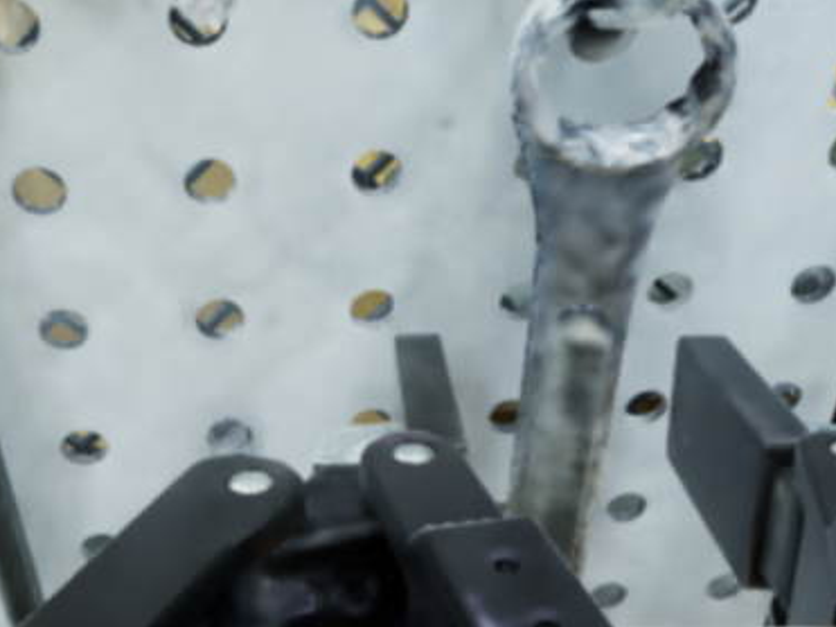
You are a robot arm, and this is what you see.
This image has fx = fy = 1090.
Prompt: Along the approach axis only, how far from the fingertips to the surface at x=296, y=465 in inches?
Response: 0.8

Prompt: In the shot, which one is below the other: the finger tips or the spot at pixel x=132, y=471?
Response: the spot at pixel x=132, y=471

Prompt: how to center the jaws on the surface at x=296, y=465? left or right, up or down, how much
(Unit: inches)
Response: 1.6 to the left / 1.0 down

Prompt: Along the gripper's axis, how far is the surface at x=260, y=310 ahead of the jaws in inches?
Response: 0.4

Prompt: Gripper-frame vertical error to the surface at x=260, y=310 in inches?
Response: 0.4 up

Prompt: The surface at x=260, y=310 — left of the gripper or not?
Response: yep

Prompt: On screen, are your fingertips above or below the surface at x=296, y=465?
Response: above

